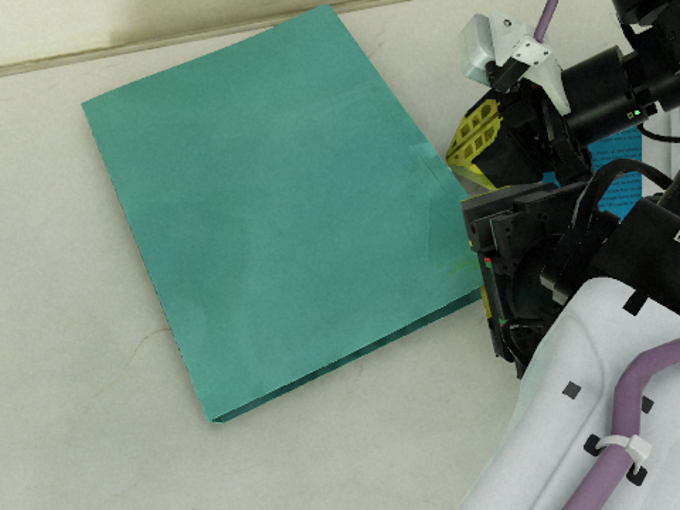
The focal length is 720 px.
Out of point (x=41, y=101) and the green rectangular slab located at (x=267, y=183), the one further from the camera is point (x=41, y=101).
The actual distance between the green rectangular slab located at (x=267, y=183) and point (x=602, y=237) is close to 34.4 centimetres.
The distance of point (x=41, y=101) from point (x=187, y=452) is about 36.0 centimetres.
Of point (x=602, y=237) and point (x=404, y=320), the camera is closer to point (x=602, y=237).
